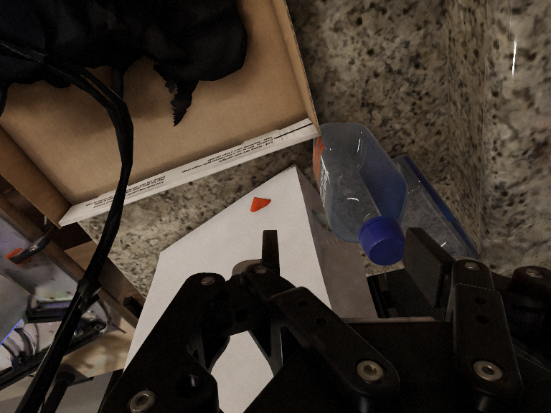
estimated depth of the water bottle seen at column 349, row 174:
25.2 centimetres
the spot at pixel column 392, row 138 distance from lens:
36.8 centimetres
farther target (the spot at pixel column 115, row 108, the spot at pixel column 301, row 119):
the spot at pixel column 301, row 119
nearest to cam (the spot at pixel column 146, row 155|the spot at pixel column 430, row 20):
the spot at pixel column 430, row 20
nearer the camera, the spot at pixel column 177, row 229 or the spot at pixel column 481, row 72:
the spot at pixel column 481, row 72
measured distance the spot at pixel column 146, row 155 to the water bottle seen at column 349, row 174:
23.7 centimetres
